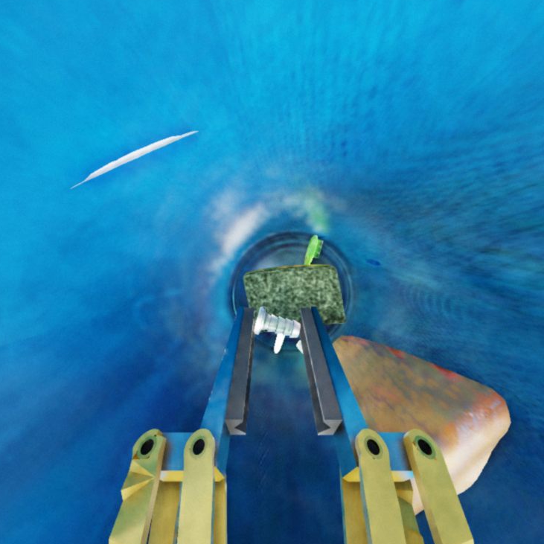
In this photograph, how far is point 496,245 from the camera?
9.7cm

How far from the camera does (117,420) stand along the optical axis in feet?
0.29

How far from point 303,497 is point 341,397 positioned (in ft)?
0.40

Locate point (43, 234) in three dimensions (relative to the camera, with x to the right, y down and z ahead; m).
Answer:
(-0.067, -0.011, 0.048)

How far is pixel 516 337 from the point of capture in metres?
0.10

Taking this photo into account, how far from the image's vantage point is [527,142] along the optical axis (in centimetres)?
6.3

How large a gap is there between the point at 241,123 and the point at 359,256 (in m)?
0.20

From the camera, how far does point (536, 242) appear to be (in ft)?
0.28

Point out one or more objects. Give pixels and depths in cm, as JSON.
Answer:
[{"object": "small metal hose fitting", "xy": [266, 321], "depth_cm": 12.6}]

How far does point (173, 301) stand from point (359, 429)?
0.13 m

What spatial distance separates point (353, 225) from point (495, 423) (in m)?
0.17

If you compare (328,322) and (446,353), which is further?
(328,322)

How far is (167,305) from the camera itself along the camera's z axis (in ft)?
0.40

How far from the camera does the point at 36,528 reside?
5.8 cm

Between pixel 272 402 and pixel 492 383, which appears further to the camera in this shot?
pixel 272 402

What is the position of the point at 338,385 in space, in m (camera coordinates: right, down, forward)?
(0.032, 0.055, 0.079)

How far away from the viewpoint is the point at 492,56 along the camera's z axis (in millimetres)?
48

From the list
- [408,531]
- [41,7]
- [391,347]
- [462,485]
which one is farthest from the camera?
[391,347]
